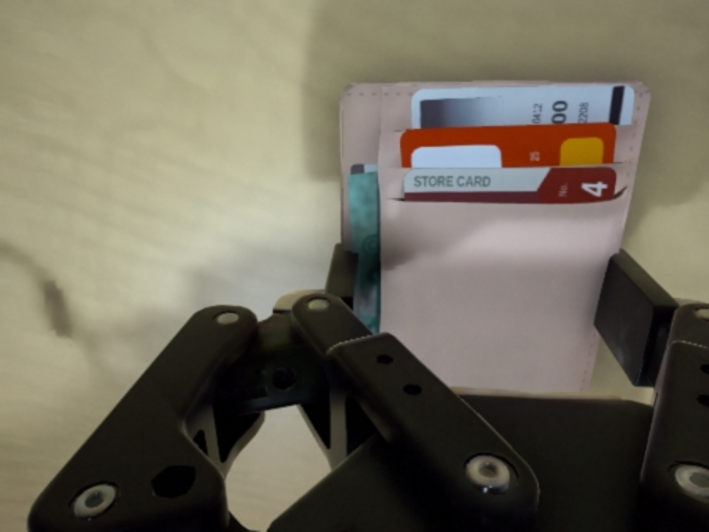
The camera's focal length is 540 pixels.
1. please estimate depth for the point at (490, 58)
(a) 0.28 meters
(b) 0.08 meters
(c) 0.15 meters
(c) 0.15 meters
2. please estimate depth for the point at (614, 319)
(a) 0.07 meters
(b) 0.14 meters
(b) 0.14 meters
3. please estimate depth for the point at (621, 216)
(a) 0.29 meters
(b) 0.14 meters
(b) 0.14 meters
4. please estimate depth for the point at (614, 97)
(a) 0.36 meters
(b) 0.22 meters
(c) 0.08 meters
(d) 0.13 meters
(d) 0.13 meters
